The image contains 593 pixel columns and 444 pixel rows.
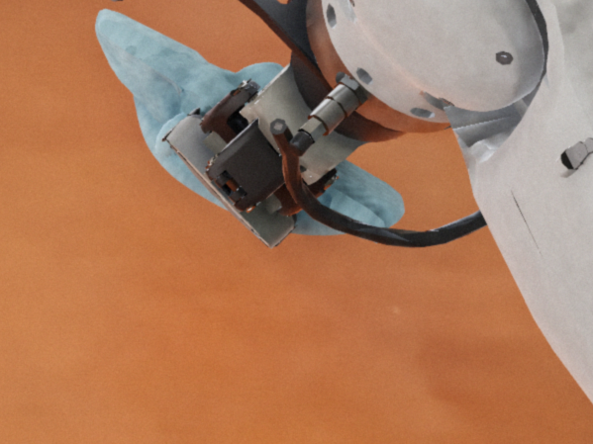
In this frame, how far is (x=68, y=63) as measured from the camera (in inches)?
45.81

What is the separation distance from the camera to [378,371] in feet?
3.59

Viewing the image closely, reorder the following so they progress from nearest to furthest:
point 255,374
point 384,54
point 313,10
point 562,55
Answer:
point 562,55 → point 384,54 → point 313,10 → point 255,374

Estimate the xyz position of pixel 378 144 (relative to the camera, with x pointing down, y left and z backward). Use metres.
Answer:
(-0.033, -0.035, -1.149)

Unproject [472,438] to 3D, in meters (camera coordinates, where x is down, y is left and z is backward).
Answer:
(0.087, -0.070, -1.080)

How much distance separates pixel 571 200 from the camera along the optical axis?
0.79 metres

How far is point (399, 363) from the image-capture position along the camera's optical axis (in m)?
1.10

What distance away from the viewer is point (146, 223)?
1125 millimetres

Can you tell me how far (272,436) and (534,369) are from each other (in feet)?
0.36

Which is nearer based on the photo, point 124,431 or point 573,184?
point 573,184

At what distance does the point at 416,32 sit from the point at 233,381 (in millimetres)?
302

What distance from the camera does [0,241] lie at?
43.98 inches

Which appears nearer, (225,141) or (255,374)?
(225,141)

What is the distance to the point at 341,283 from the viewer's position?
1114mm

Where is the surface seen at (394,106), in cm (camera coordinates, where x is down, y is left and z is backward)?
(-3.8, -3.2, -89.1)

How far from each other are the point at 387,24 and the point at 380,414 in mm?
291

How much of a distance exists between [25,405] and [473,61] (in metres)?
0.34

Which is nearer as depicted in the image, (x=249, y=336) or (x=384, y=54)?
(x=384, y=54)

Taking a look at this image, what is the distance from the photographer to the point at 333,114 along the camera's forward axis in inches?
35.25

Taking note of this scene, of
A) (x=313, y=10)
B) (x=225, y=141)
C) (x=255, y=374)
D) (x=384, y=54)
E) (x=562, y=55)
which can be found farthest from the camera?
(x=255, y=374)

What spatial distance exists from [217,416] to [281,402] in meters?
0.03

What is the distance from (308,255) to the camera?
1.12 metres

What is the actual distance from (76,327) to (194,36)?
5.98 inches
